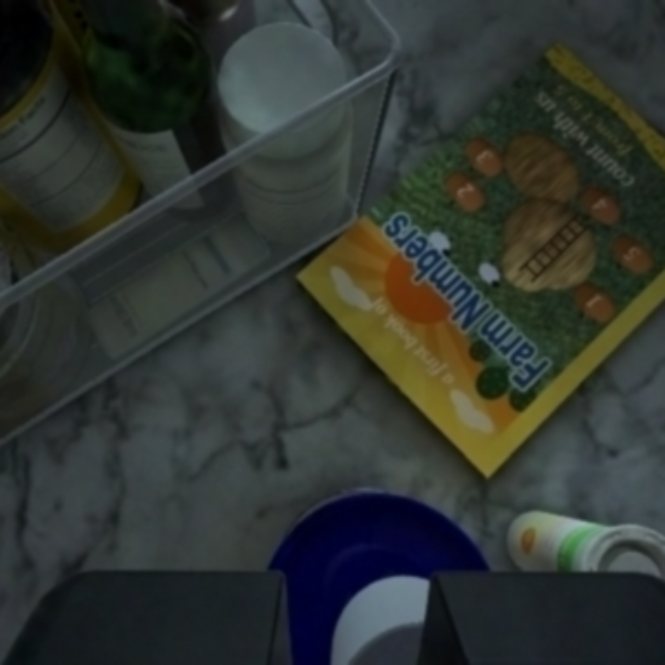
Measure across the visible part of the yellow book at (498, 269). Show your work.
True size ≈ 19.1 cm
Edge pixels: (388, 380), (646, 123)
Size in pixels = √((646 − 388)² + (380 − 123)²) = 364 px
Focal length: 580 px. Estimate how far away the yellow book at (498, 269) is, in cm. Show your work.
Distance = focal length × true size ÷ size in pixels = 580 × 19.1 ÷ 364 = 30.4 cm
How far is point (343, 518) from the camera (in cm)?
21.5
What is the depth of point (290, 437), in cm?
28.6
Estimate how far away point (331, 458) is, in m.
0.283
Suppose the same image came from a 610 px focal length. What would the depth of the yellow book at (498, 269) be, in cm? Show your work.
Distance = focal length × true size ÷ size in pixels = 610 × 19.1 ÷ 364 = 32.0 cm
